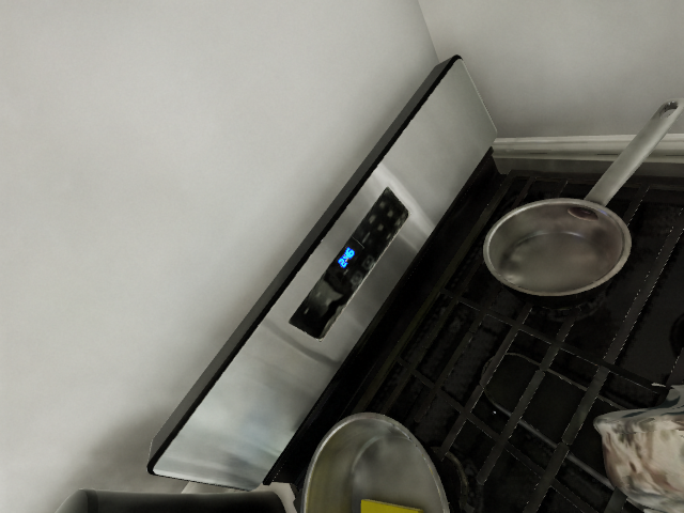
(1) Guess how far the spot at pixel <383, 252> is from the lens.
Solution: 44.1 centimeters
(2) Guess how far the stove at <586, 404> is from the lens.
Solution: 31.8 centimeters
(3) Guess how far the spot at pixel <461, 145> is from the lens.
Solution: 47.3 centimeters
(4) Guess how far the silver saucepan at <556, 244> is from the lens.
Solution: 41.9 centimeters
(5) Guess how far the spot at pixel <563, 248> is from the lens.
Solution: 41.0 centimeters
(6) Guess how far the spot at pixel <335, 309> is from the lens.
Solution: 41.9 centimeters
(7) Of the two, the spot at pixel <518, 37> and the spot at pixel <76, 134>, which one is farther back?
Solution: the spot at pixel <518, 37>
(8) Could you estimate how far the spot at pixel <236, 193> is from the camera?
Solution: 41.9 centimeters
